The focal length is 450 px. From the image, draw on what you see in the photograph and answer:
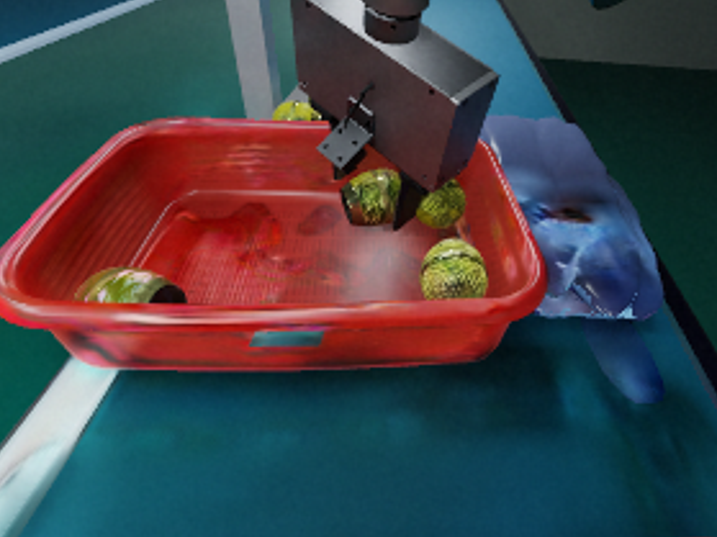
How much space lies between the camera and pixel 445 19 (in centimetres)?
114.6

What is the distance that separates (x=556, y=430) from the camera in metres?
0.291

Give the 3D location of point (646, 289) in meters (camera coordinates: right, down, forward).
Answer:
(0.230, 0.016, 0.332)

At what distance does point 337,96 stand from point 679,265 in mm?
1646

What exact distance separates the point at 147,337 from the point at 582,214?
0.361m

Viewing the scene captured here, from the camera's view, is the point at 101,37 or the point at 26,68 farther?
the point at 101,37

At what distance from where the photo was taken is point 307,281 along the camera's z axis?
1.287 ft

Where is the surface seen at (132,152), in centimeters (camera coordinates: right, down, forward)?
(-19.5, -10.4, 42.2)

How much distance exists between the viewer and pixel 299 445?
0.295 meters

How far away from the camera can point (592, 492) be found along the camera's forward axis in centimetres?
26.2

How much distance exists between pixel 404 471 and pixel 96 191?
0.308m

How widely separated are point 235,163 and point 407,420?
0.999 feet

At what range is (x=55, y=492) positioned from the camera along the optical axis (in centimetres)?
28.4

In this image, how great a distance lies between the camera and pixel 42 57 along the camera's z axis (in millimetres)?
852

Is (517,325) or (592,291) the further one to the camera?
(517,325)

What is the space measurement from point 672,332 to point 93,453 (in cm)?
42.0

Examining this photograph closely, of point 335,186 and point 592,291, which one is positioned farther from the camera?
point 335,186

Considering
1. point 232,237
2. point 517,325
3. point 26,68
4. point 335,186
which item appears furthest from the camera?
point 26,68

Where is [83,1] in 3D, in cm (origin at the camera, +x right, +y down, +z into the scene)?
(-67.7, -67.8, 119.0)

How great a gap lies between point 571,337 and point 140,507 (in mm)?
307

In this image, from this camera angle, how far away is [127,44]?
3.012ft

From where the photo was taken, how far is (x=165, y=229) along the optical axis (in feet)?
1.448

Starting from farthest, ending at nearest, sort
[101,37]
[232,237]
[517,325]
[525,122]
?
[101,37], [525,122], [232,237], [517,325]
